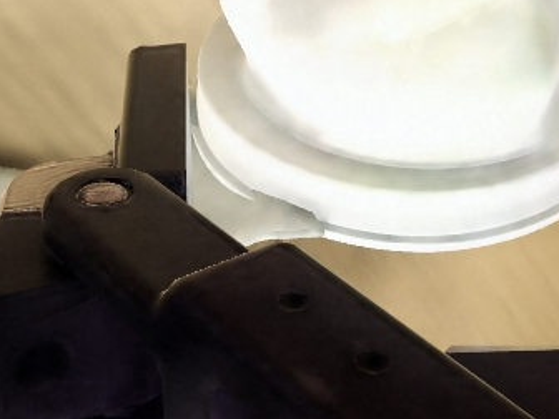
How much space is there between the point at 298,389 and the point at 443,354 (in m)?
0.01

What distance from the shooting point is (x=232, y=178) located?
0.666 ft

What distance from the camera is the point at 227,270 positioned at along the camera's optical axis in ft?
0.32

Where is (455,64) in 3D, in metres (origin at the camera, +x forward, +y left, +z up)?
(0.176, -0.025, 0.020)

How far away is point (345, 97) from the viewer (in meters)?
0.18

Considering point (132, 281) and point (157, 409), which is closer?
point (132, 281)

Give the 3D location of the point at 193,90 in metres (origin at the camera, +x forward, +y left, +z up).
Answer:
(0.220, 0.015, 0.021)

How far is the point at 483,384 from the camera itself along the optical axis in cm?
8.4

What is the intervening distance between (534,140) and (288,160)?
0.04 m

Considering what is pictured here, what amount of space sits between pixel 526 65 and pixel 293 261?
93mm

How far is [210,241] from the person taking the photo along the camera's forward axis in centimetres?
10.8

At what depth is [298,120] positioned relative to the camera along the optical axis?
7.61 inches

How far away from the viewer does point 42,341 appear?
114mm

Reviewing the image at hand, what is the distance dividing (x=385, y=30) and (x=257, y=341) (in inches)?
3.75

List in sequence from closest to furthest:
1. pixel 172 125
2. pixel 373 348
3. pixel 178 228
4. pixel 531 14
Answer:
pixel 373 348 → pixel 178 228 → pixel 172 125 → pixel 531 14

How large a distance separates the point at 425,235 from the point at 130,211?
0.09 m

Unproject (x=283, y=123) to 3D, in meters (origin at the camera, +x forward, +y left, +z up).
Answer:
(0.197, -0.001, 0.013)

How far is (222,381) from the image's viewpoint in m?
0.09

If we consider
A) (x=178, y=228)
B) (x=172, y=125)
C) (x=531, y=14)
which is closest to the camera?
(x=178, y=228)

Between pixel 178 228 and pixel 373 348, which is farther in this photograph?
pixel 178 228

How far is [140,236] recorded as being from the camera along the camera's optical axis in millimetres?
109

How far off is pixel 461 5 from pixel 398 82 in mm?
14

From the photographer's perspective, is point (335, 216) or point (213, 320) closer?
point (213, 320)
